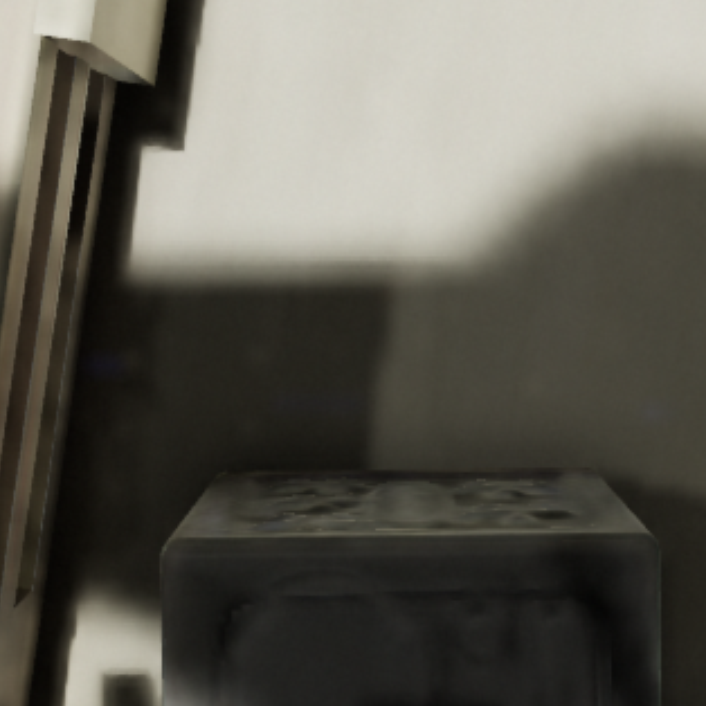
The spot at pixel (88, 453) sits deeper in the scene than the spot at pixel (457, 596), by 0.053 metres.
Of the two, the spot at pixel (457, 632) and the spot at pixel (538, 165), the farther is the spot at pixel (538, 165).
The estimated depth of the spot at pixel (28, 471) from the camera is 0.201 metres.
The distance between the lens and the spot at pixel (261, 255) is 0.221 metres.
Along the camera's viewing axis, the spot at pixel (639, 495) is 0.222 metres out.
